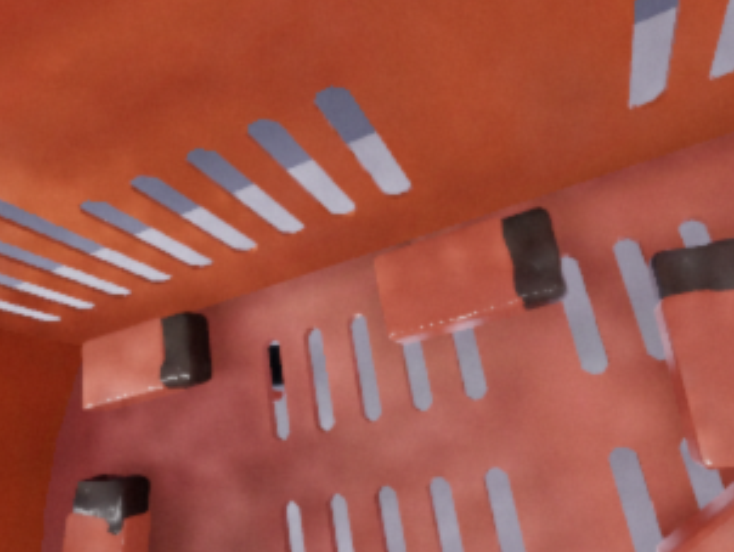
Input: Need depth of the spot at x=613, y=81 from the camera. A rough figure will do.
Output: 0.09 m.
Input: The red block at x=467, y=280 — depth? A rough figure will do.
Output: 0.11 m.
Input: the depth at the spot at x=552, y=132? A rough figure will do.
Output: 0.10 m.
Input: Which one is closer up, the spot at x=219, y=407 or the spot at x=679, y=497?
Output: The spot at x=679, y=497.
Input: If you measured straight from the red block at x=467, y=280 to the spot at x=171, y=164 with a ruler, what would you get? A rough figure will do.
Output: 0.07 m.
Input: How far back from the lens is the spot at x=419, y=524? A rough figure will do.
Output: 0.11 m.
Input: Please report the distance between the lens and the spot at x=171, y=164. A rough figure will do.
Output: 0.10 m.
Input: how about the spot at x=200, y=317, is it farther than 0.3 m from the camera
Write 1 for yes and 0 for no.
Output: 0
